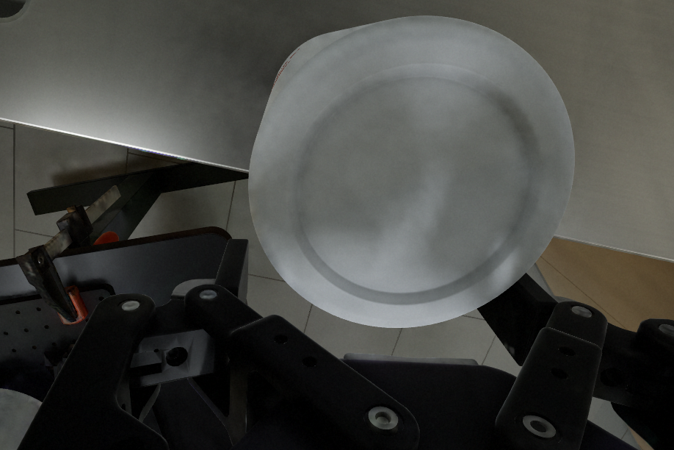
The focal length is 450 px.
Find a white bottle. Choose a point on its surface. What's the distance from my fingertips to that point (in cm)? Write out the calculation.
Where the fingertips would meet: at (357, 254), depth ≈ 17.4 cm
White bottle: at (438, 179), depth ≈ 12.1 cm
Ahead = object depth - fingertip depth = 12.1 - 17.4 = -5.3 cm
Right of the fingertips ≈ 1.3 cm
Down from the fingertips ≈ -2.5 cm
Total distance = sqrt(ahead^2 + right^2 + down^2) = sqrt((-5.3)^2 + 1.3^2 + (-2.5)^2) = 6.0 cm
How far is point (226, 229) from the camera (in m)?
1.308
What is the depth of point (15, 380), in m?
0.559
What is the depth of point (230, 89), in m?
0.334
